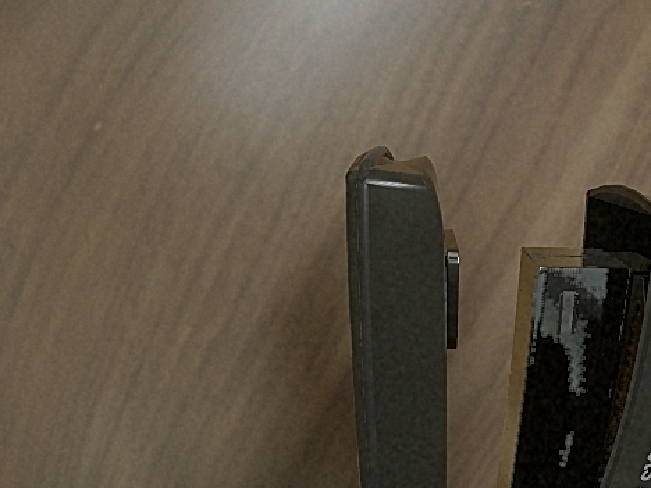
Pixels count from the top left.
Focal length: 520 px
the black stapler at pixel (615, 448) distance from viewpoint:
5.8cm.
the spot at (241, 238) distance from viewpoint:
14.6cm.
the spot at (411, 401) distance from viewpoint:
6.0cm.
the spot at (448, 35) distance from viewpoint:
14.1cm.
the spot at (57, 54) distance from viewpoint:
13.1cm.
